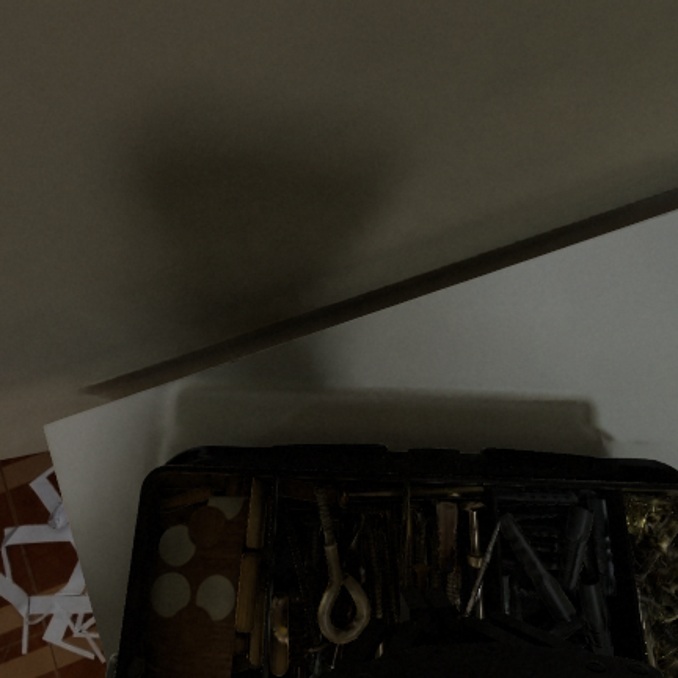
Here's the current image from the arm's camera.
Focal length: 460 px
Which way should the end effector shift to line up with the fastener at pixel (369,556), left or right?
left
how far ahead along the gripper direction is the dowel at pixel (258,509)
approximately 2.3 cm
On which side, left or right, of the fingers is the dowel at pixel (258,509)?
left
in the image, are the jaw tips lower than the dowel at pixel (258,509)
yes
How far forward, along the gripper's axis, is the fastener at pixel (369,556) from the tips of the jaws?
approximately 1.9 cm
